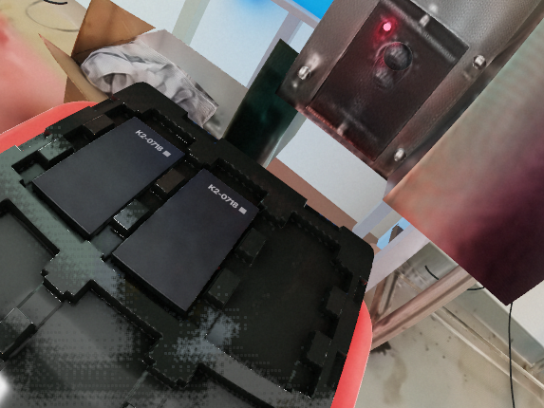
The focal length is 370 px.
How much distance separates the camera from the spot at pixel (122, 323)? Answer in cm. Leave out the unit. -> 15.1
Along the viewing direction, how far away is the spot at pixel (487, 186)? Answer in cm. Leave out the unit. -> 18.5
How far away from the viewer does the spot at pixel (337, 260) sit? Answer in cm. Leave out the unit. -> 23.6
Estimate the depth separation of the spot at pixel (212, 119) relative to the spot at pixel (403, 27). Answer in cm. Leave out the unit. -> 63.7
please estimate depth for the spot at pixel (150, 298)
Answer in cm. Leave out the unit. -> 16.5
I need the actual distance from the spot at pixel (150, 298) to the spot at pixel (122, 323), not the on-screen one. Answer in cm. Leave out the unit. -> 1.9
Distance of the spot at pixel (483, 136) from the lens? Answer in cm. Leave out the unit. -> 17.3
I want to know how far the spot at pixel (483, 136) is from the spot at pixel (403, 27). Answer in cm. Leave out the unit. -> 7.9
